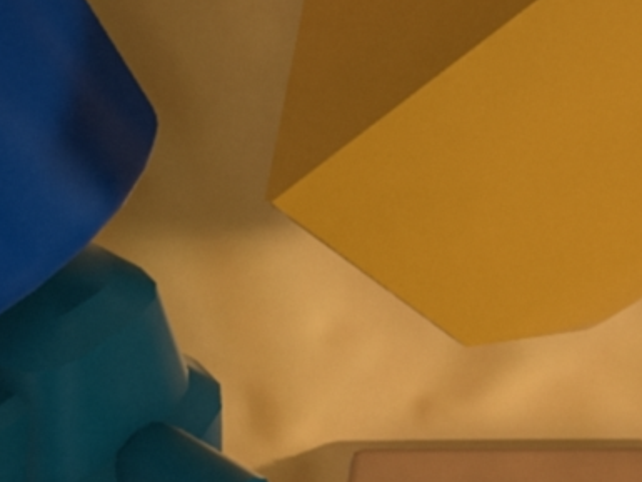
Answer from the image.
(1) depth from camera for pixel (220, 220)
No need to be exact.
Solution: 4in
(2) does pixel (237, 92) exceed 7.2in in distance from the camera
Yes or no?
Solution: no
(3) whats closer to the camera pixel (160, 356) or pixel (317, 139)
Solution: pixel (317, 139)
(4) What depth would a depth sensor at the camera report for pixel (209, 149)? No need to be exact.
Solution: 4in
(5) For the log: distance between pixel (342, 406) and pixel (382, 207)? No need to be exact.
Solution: 2in
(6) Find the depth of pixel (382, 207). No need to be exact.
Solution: 3in
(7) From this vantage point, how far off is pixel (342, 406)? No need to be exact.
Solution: 5in
